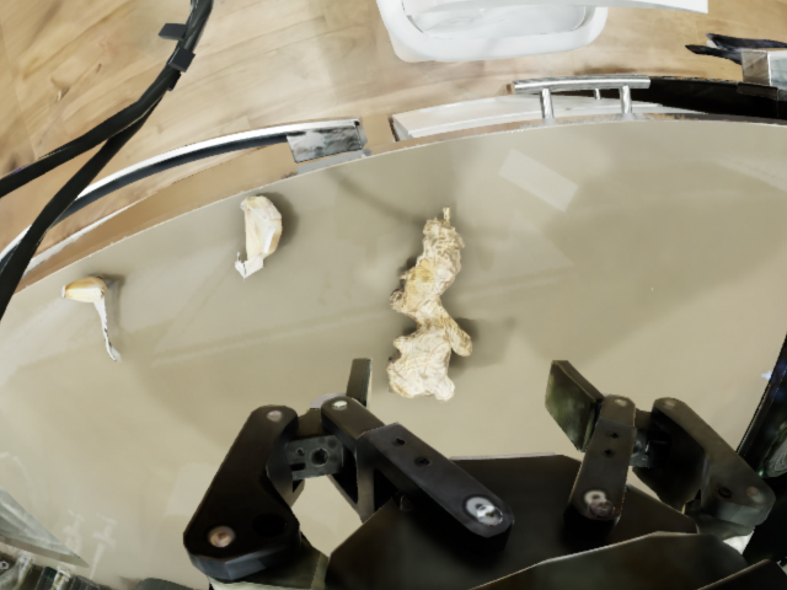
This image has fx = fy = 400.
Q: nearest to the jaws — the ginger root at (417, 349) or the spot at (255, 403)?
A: the ginger root
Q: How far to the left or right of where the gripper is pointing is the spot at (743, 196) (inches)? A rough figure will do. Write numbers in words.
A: right by eight inches
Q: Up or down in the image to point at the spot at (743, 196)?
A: up
